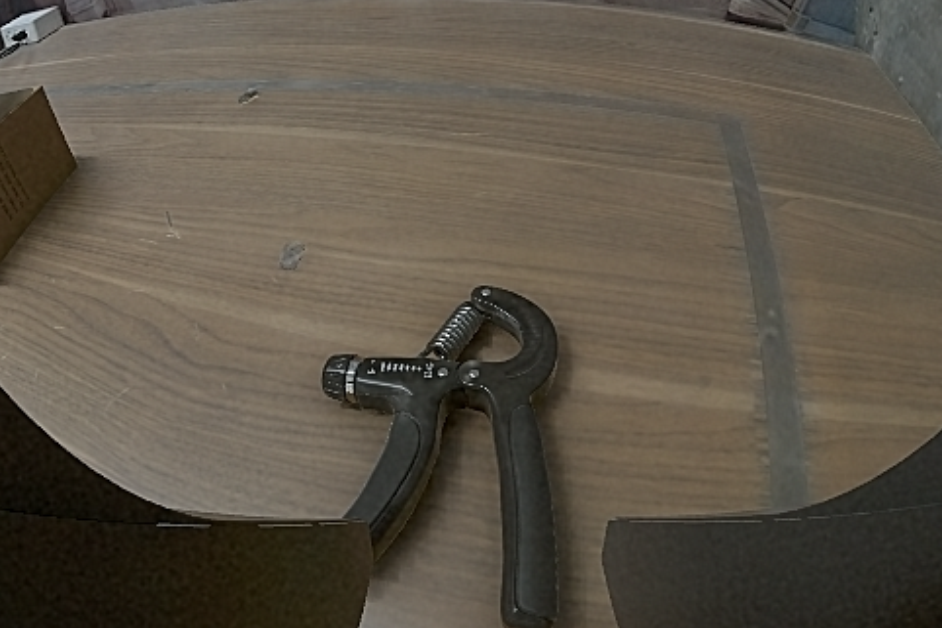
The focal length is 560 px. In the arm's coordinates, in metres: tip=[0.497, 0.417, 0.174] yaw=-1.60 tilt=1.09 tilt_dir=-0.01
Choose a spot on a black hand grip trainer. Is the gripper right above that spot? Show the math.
Black hand grip trainer: at (428, 380)
Going straight down, the gripper lands at: (494, 621)
Error right in the picture ≈ -0.026 m
Error up in the picture ≈ 0.094 m
Picture right, in the arm's axes = (cos(yaw), sin(yaw)) = (cos(-1.60), sin(-1.60)) = (-0.029, -1.000)
Picture up, in the arm's axes = (-sin(yaw), cos(yaw)) = (1.000, -0.029)
Move = error right × picture right + error up × picture up = -0.026 × (-0.029, -1.000) + 0.094 × (1.000, -0.029) = (0.095, 0.023) m
Goal = tip + move = (0.497, 0.417) + (0.095, 0.023) = (0.592, 0.440) m
Length of the move = √(0.095² + 0.023²) = 0.098 m
Lined up (within 0.02 m)? 0.098 ≥ 0.02, so no
